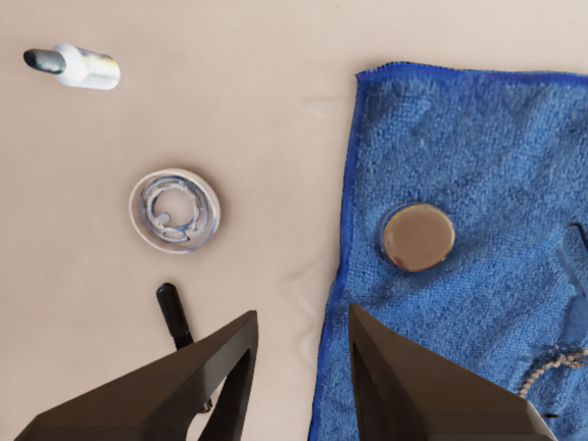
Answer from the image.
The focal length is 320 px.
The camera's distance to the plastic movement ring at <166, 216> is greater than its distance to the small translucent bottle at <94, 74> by 3cm.
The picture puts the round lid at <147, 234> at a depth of 19cm.
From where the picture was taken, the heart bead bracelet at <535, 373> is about 20cm away.
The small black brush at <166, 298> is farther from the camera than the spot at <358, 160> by 4cm.
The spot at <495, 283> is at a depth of 19cm.
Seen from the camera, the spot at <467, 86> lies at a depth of 16cm.
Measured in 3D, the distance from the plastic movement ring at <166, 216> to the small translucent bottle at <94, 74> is 8cm.
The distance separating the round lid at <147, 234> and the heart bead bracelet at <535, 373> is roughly 26cm.
